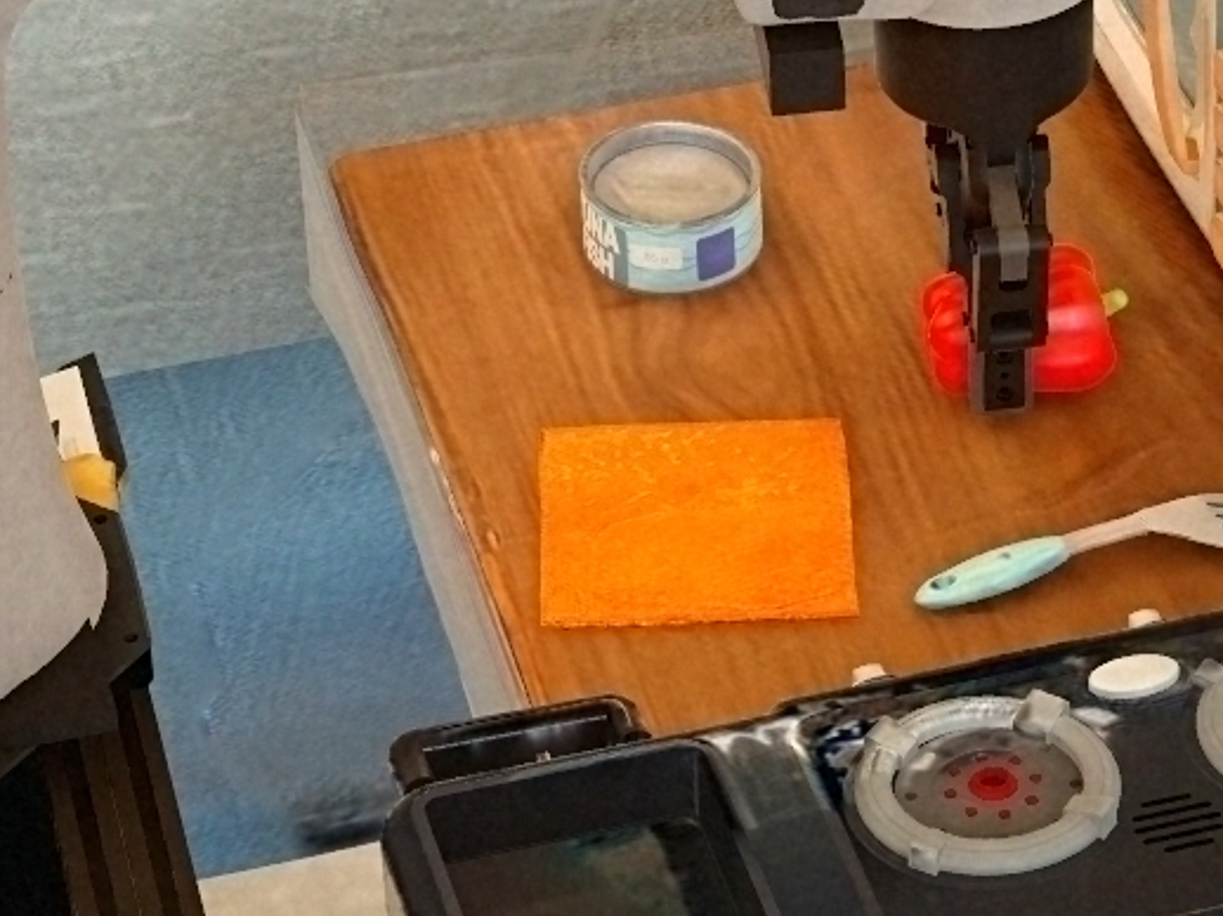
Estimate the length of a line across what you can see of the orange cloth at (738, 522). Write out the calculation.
Actual span ≈ 10.6 cm
Edge pixels: (540, 529), (849, 519)
Apparent span = √((849 - 540)² + (529 - 519)²) = 309 px
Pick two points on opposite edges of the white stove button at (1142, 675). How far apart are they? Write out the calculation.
Actual span ≈ 3.0 cm
Edge pixels: (1088, 684), (1180, 669)
Apparent span = √((1180 - 1088)² + (684 - 669)²) = 93 px
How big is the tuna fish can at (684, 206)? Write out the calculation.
Actual span ≈ 6.3 cm
Edge pixels: (583, 211), (759, 203)
Apparent span = √((759 - 583)² + (211 - 203)²) = 176 px
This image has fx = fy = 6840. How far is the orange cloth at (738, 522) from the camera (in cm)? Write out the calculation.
Distance = focal length · actual span / apparent span = 6840 · 10.6 / 309 = 234.6 cm
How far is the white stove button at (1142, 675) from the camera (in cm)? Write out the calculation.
Distance = focal length · actual span / apparent span = 6840 · 3.0 / 93 = 220.6 cm
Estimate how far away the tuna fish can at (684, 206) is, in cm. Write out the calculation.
Distance = focal length · actual span / apparent span = 6840 · 6.3 / 176 = 244.8 cm
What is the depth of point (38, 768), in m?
2.312
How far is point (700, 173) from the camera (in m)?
2.465
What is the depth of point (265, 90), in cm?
270.0
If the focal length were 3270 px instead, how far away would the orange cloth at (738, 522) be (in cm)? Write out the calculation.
Distance = focal length · actual span / apparent span = 3270 · 10.6 / 309 = 112.2 cm
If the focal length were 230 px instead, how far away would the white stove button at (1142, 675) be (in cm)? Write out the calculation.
Distance = focal length · actual span / apparent span = 230 · 3.0 / 93 = 7.4 cm
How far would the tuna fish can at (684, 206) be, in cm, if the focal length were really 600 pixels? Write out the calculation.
Distance = focal length · actual span / apparent span = 600 · 6.3 / 176 = 21.5 cm
